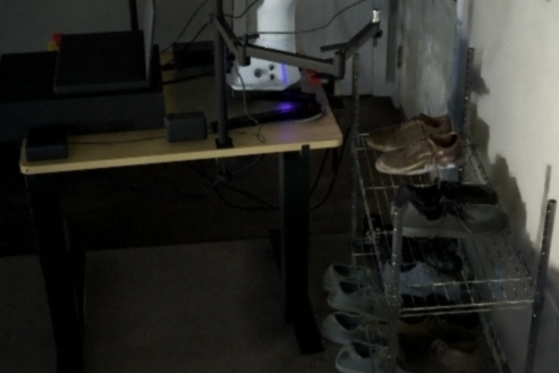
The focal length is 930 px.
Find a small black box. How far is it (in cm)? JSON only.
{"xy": [43, 143], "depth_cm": 243.6}
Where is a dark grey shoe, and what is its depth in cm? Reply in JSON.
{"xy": [439, 219], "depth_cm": 257.0}
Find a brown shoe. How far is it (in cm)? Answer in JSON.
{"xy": [428, 147], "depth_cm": 289.1}
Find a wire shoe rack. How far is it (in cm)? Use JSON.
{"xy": [392, 346], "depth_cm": 240.8}
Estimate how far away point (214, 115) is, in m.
2.681
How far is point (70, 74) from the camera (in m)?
2.562
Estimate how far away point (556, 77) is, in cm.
236.5
